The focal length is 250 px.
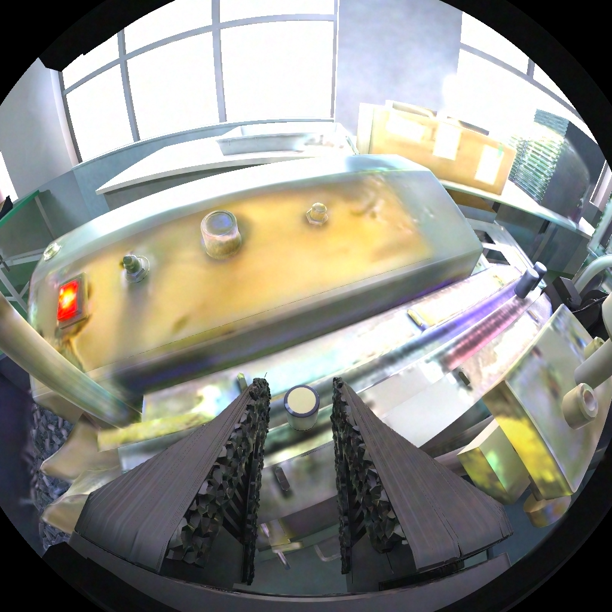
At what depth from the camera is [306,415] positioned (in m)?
0.085

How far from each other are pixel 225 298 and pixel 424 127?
726mm

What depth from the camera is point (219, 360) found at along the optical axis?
0.431 ft

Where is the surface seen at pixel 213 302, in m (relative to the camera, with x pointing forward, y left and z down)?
(0.124, 0.048, -0.002)

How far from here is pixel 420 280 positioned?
161 millimetres

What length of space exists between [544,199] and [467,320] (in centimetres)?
110.5

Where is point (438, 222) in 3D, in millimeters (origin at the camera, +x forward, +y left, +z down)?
(173, -105, -66)

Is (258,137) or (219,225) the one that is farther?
(258,137)

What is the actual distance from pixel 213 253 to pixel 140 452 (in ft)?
0.366

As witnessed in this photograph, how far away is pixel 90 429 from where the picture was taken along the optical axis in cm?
8.7

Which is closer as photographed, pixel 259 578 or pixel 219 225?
pixel 219 225

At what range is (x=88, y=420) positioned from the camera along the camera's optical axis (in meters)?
0.086

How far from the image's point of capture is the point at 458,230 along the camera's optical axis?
0.573 feet

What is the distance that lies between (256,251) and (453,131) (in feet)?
2.430

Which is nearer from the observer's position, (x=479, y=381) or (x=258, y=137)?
(x=479, y=381)

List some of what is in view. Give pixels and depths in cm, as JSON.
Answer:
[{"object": "white tray", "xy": [312, 131], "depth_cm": 81.3}, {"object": "red power switch", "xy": [66, 306], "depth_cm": 10.1}, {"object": "round knob", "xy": [224, 233], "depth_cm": 11.6}, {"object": "brown carton", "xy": [461, 165], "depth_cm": 58.1}]

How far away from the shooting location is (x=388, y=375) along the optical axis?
122 millimetres

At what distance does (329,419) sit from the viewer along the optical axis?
0.352 ft
